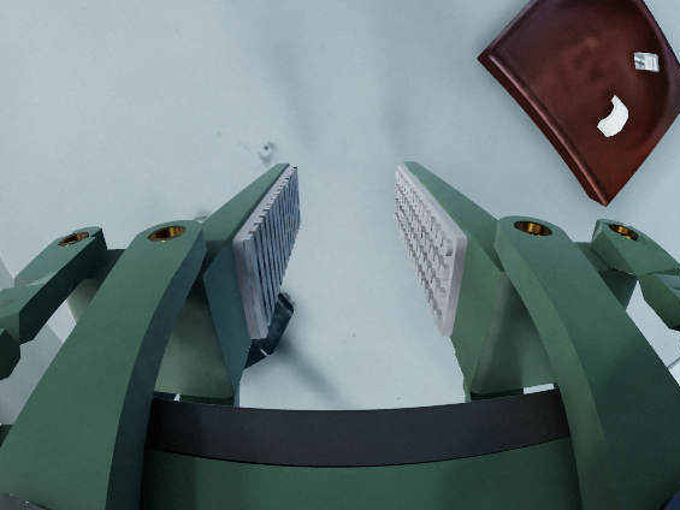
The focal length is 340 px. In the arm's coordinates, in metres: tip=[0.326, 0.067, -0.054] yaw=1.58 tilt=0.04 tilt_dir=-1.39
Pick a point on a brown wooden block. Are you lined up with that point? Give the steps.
Brown wooden block: pixel (542, 64)
Going straight down, the gripper lands at: (349, 169)
Offset right in the picture: about 0.086 m
Offset up in the picture: about 0.056 m
Picture right, in the arm's axes = (cos(yaw), sin(yaw)) = (cos(1.58), sin(1.58)) = (-0.009, 1.000)
Picture up, in the arm's axes = (-sin(yaw), cos(yaw)) = (-1.000, -0.009)
Move = offset right * picture right + offset up * picture up = 0.086 * (-0.009, 1.000) + 0.056 * (-1.000, -0.009) = (-0.057, 0.085) m
Goal = tip + move = (0.326, 0.067) + (-0.057, 0.085) = (0.269, 0.152) m
Length of the move = sqrt((-0.057)^2 + 0.085^2) = 0.102 m
Lined up (within 0.02 m)? 0.102 >= 0.02, so no
